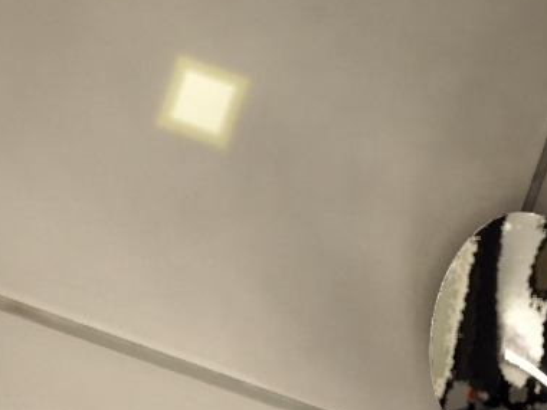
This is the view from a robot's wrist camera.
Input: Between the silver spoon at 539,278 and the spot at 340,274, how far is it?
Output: 35 mm
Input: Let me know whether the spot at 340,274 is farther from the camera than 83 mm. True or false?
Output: True
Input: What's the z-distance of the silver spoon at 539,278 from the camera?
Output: 150 mm
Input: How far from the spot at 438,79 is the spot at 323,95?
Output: 21 mm
